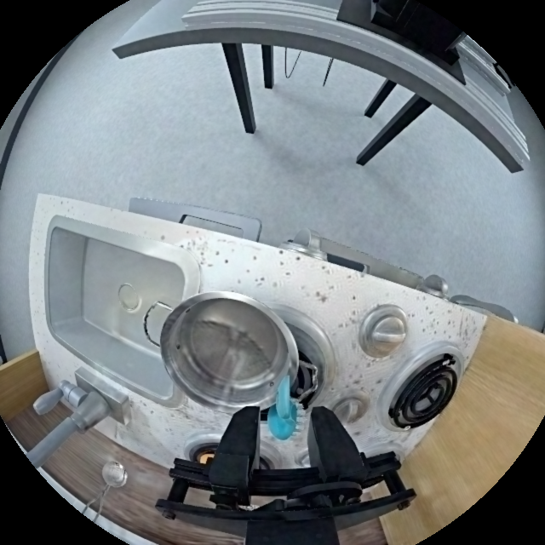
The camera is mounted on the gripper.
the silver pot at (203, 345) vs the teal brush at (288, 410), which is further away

The silver pot.

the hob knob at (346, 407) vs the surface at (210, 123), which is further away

The surface at (210, 123).

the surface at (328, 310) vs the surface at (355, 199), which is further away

The surface at (355, 199).

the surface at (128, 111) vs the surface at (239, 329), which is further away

The surface at (128, 111).

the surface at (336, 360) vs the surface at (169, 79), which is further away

The surface at (169, 79).

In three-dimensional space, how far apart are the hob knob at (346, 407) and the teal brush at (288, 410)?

Around 123 millimeters.

